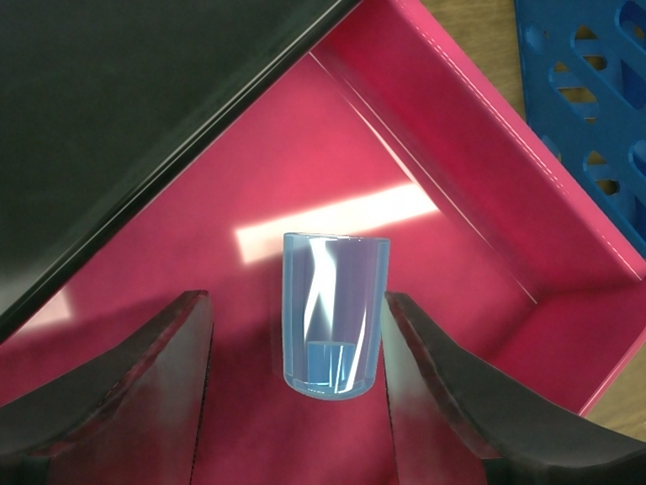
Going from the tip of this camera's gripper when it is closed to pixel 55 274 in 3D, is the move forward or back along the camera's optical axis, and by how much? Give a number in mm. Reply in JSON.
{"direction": "back", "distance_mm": 40}

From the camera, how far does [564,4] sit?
0.297m

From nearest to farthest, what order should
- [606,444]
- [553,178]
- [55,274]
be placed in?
1. [606,444]
2. [55,274]
3. [553,178]

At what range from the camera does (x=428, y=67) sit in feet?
0.485

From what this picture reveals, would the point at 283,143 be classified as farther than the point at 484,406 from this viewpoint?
Yes

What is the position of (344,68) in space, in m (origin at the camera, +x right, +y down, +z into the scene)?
(0.005, -0.042, 0.168)

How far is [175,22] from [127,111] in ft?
0.053

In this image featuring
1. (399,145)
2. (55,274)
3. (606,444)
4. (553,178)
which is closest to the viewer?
(606,444)

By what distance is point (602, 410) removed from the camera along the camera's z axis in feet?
1.120

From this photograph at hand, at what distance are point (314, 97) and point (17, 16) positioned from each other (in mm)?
79

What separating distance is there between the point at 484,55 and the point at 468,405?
0.900 ft

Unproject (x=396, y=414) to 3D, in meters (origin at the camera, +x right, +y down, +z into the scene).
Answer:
(0.014, 0.032, 0.129)

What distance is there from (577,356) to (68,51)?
0.117m

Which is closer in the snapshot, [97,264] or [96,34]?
[96,34]

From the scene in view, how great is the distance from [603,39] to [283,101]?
0.563 feet

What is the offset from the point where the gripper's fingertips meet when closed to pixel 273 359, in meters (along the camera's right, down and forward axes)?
(-0.006, 0.020, 0.022)

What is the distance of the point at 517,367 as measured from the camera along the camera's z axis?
165 mm

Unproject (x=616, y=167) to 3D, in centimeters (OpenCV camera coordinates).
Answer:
(11.8, -3.0, 27.7)

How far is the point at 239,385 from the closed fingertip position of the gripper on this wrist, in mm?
35

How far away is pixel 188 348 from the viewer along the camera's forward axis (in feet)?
0.409

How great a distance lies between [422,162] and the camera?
6.85 inches

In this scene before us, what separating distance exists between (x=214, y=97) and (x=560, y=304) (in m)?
0.107

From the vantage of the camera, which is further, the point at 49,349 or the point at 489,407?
the point at 49,349

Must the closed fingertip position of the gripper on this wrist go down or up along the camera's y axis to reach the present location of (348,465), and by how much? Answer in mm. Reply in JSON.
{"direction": "down", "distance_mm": 47}

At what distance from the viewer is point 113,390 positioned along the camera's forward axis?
0.089 m

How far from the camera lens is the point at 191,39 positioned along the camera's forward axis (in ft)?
0.355

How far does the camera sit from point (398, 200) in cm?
17.3
